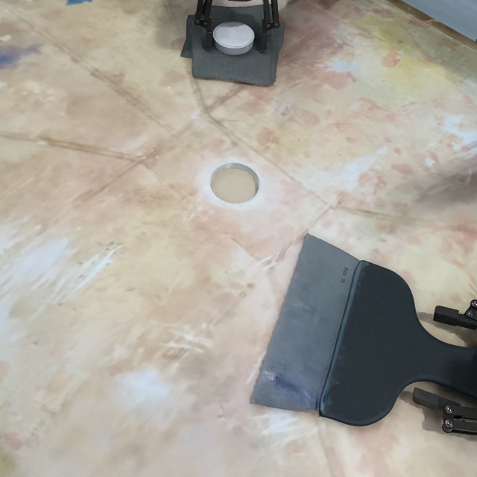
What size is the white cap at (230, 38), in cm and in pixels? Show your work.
Physical size: about 5.0 cm
Opposite edges: (214, 38), (254, 38)
Size in the image = 254 - 214 = 40 px
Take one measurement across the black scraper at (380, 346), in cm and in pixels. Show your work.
Physical size: about 13.6 cm
Opposite edges: (354, 426), (403, 280)
Size in the image = sqrt((403 - 354)^2 + (426 - 280)^2) = 154 px
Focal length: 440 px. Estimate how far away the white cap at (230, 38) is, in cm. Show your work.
Distance from the camera = focal length * physical size / size in the image = 440 * 5.0 / 40 = 55.0 cm
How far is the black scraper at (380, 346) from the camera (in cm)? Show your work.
Distance from the camera = focal length * physical size / size in the image = 440 * 13.6 / 154 = 38.9 cm
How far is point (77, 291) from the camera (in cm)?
39.0
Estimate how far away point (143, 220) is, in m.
0.429
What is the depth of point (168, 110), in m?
0.501
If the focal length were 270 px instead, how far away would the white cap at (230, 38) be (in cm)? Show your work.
Distance from the camera = focal length * physical size / size in the image = 270 * 5.0 / 40 = 33.8 cm
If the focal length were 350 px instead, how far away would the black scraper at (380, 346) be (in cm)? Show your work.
Distance from the camera = focal length * physical size / size in the image = 350 * 13.6 / 154 = 30.9 cm
